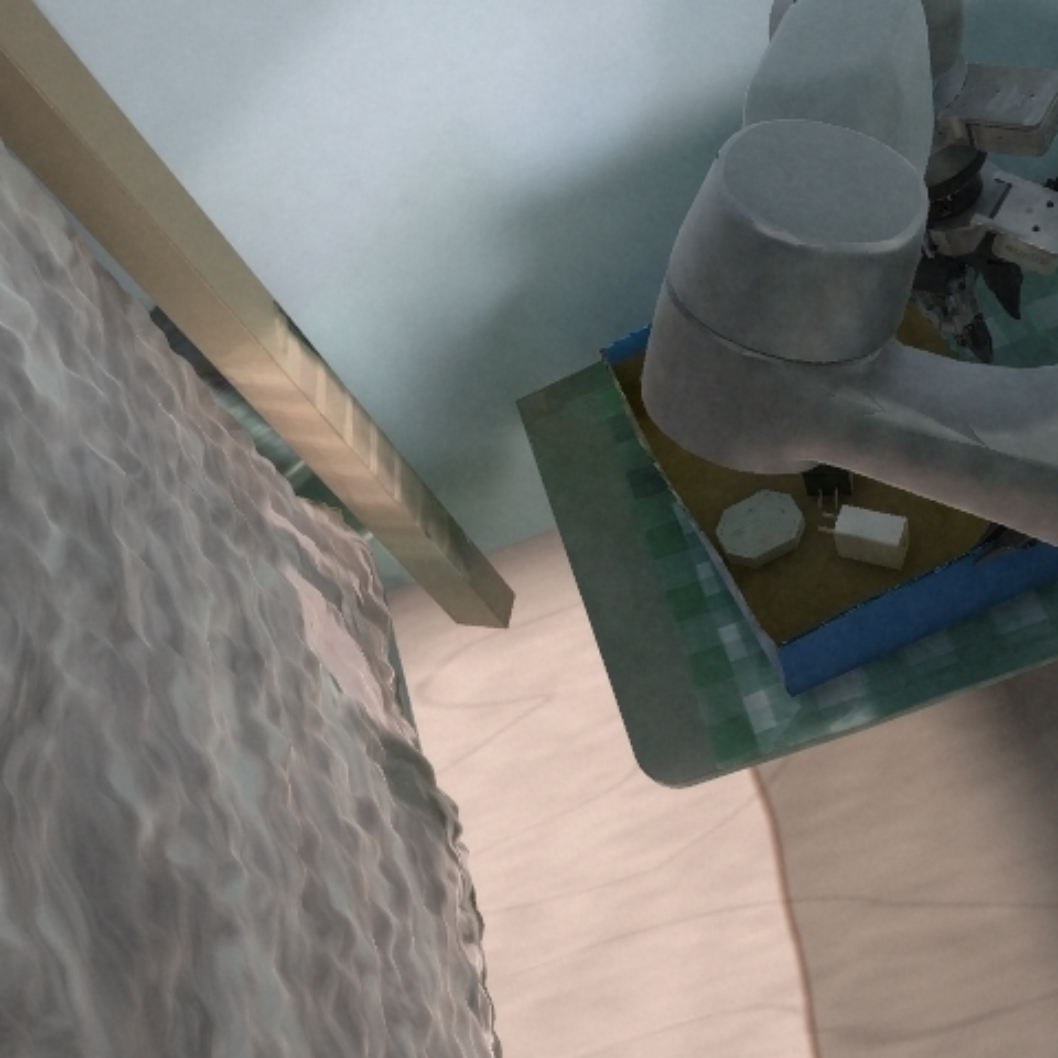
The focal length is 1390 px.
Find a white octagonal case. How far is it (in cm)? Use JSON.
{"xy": [748, 543], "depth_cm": 115.4}
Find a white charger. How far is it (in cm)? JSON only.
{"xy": [856, 532], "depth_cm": 109.7}
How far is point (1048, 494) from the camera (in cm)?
50.5
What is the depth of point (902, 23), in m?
0.68
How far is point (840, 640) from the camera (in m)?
1.04
